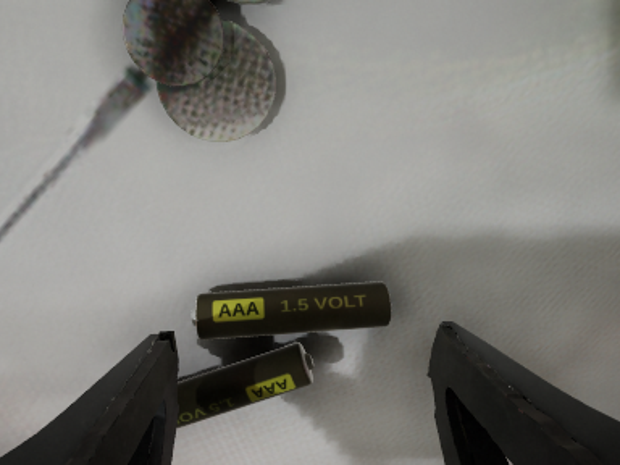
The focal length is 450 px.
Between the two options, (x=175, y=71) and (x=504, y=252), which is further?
(x=504, y=252)

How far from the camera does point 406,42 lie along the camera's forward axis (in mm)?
90

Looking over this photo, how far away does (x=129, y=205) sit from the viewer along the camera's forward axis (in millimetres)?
96

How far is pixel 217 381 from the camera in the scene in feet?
0.35

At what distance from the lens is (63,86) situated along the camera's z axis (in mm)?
85

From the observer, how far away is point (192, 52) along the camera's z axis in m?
0.08

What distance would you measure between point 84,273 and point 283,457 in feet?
0.24

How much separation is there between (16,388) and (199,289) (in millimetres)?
54

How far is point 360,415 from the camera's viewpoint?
125 mm

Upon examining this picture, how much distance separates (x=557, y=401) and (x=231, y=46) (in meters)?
0.08

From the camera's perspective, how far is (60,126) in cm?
8.8

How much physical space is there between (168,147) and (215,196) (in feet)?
0.04

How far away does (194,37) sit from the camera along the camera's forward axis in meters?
0.08

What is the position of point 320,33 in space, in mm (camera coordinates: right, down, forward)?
(2, -38, 87)

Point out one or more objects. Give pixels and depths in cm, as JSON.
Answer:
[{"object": "dark aaa battery", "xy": [317, 305], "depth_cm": 9.9}, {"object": "grey disc", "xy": [168, 39], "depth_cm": 8.0}]

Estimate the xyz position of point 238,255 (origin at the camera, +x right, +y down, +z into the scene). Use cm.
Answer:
(-1.6, 0.5, 10.3)

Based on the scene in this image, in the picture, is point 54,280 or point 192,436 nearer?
point 54,280
